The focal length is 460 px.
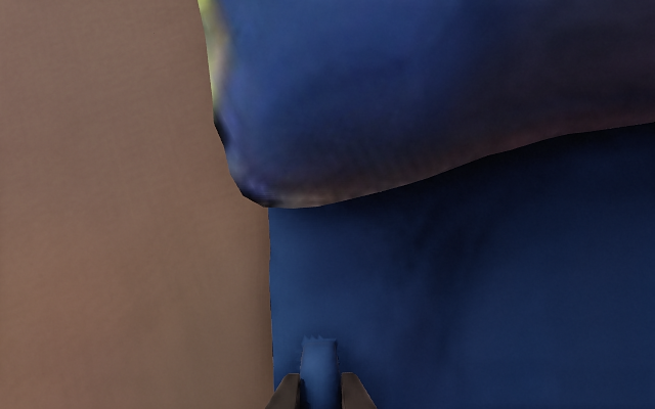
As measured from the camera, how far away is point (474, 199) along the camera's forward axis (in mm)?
127

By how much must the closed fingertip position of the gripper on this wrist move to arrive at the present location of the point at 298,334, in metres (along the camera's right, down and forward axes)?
(-0.006, -0.011, 0.009)

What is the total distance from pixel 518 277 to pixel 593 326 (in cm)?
2.2

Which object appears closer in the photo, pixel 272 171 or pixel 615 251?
pixel 272 171

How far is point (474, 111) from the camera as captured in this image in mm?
114

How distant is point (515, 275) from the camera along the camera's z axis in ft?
0.413

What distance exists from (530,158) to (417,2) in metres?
0.065

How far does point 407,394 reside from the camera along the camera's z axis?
11.2cm

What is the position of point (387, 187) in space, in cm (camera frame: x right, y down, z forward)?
(1.4, -0.4, 10.5)

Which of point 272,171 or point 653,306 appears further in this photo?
point 653,306

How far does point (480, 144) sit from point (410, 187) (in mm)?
21

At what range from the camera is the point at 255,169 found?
96 millimetres

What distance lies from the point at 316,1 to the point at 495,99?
0.053 metres

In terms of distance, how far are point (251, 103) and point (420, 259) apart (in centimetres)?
5.9

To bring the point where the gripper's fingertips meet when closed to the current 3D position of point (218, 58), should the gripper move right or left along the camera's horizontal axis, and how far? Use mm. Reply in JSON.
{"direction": "left", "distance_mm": 21}

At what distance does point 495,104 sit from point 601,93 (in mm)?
28

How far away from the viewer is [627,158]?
0.135 metres

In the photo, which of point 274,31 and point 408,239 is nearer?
point 274,31

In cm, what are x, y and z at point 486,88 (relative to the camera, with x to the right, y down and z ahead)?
(3.9, -2.8, 11.2)

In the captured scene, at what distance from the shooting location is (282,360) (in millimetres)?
112

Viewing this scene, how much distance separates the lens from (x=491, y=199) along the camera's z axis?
0.424ft

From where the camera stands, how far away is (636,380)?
0.388ft

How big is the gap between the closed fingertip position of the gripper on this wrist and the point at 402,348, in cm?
2.4

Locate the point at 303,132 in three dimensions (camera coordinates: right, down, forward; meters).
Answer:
(-0.005, -0.015, 0.097)
